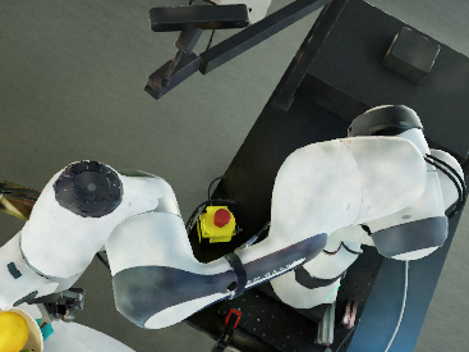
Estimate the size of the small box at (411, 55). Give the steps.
Actual size ~ 12.4 cm
Edges: (391, 44), (431, 66)
Apparent size = sqrt((431 - 391)**2 + (66 - 44)**2) = 46 px
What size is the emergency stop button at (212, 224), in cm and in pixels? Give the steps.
Actual size ~ 9.0 cm
Edges: (197, 226), (235, 223)
Apparent size = sqrt((235 - 197)**2 + (226 - 223)**2) = 38 px
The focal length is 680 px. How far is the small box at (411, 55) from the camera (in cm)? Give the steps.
Distance from the camera = focal length * actual size / apparent size = 680 * 12.4 / 46 = 183.3 cm
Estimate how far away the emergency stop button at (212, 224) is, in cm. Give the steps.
Distance from the camera = focal length * actual size / apparent size = 680 * 9.0 / 38 = 161.1 cm
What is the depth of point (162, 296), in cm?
72.4
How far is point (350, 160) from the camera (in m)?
0.811
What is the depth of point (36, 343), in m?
1.080
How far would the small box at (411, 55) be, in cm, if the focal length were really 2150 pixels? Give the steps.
Distance from the camera = focal length * actual size / apparent size = 2150 * 12.4 / 46 = 579.6 cm
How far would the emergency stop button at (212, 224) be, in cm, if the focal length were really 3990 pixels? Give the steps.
Distance from the camera = focal length * actual size / apparent size = 3990 * 9.0 / 38 = 945.0 cm
